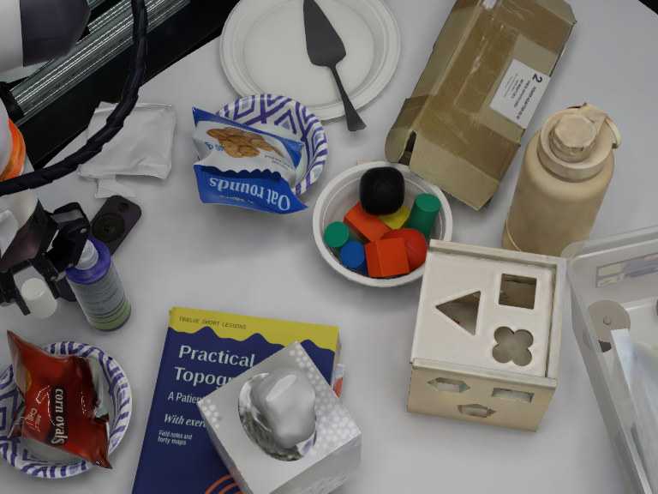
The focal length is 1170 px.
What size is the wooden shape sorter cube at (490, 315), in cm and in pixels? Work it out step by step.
Actual size: about 19.2 cm
Edges: (476, 422), (500, 248)
Apparent size = sqrt((500 - 476)^2 + (422 - 248)^2) = 176 px
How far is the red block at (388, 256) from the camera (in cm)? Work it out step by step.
Actual size: about 4.3 cm
Edges: (366, 260), (405, 254)
Apparent size = sqrt((405 - 366)^2 + (260 - 254)^2) = 39 px
Depth = focal length * actual size / apparent size = 1170 * 4.3 / 39 = 129.0 cm
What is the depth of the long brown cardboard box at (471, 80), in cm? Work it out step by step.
Actual size: about 13.9 cm
Edges: (428, 58), (533, 112)
Apparent size = sqrt((533 - 428)^2 + (112 - 58)^2) = 118 px
Depth = focal length * actual size / apparent size = 1170 * 13.9 / 118 = 137.8 cm
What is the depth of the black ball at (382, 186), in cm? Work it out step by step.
Actual size: about 5.5 cm
Edges: (382, 166), (382, 215)
Apparent size = 215 - 166 = 49 px
Depth = focal length * actual size / apparent size = 1170 * 5.5 / 49 = 131.3 cm
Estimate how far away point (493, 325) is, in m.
1.157
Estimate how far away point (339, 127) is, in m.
1.418
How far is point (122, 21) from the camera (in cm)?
144.4
